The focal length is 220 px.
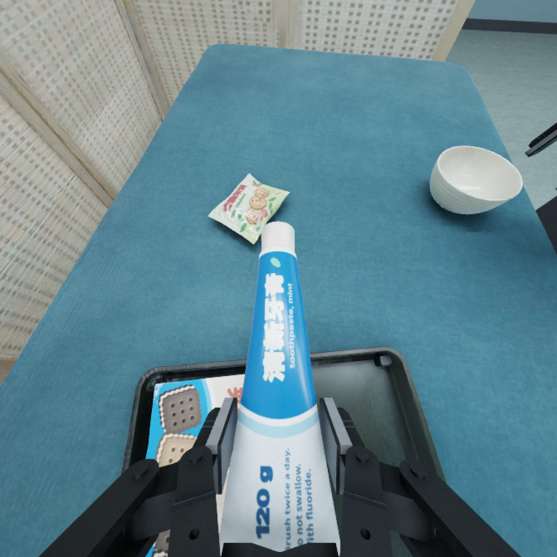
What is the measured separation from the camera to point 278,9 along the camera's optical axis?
646 mm

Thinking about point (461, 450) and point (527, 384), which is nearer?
point (461, 450)

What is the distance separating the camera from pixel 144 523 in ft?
0.25

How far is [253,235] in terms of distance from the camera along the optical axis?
1.075 ft

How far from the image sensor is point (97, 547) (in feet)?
0.20

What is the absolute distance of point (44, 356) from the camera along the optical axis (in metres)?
0.27

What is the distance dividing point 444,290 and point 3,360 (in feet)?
2.74

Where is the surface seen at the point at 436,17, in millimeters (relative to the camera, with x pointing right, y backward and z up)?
(440, -626, 731)

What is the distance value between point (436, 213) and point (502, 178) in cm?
10.5

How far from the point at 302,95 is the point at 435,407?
656 mm

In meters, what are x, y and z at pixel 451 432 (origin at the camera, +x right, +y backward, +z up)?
(0.186, -0.242, -0.166)

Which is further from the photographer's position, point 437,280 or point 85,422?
point 437,280

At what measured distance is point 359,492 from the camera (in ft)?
0.24

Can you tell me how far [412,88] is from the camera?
55.0 centimetres

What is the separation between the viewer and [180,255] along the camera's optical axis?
334 millimetres

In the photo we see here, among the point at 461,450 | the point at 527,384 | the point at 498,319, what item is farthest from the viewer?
the point at 498,319

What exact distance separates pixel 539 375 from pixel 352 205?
0.32 m
